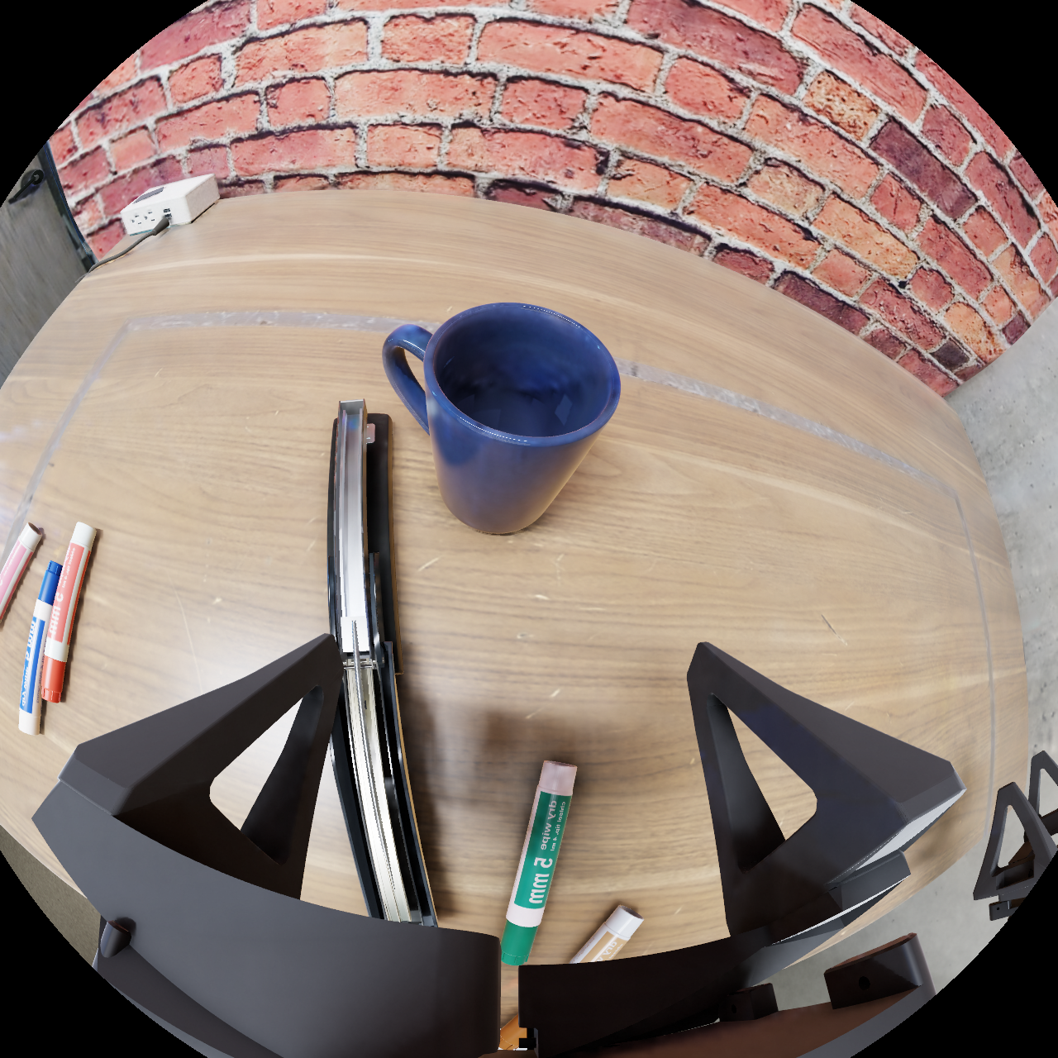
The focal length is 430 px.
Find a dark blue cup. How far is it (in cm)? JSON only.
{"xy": [523, 371], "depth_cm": 21.1}
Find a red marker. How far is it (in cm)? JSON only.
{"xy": [78, 554], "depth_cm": 16.5}
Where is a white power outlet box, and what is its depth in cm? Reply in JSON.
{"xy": [175, 211], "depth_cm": 29.8}
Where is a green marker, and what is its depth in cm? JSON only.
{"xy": [529, 912], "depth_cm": 14.8}
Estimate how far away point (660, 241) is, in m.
0.441
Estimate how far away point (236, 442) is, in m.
0.232
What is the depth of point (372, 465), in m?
0.230
